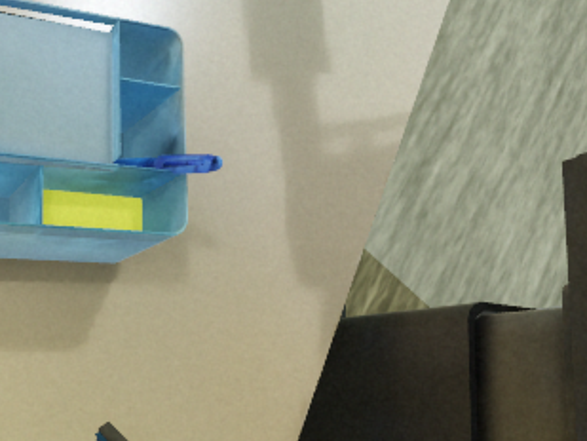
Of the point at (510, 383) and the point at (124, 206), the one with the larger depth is the point at (510, 383).
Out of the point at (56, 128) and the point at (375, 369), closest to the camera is the point at (56, 128).
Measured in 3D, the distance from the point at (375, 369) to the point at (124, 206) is 28.7 centimeters.
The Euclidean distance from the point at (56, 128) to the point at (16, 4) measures 8.0 centimeters.
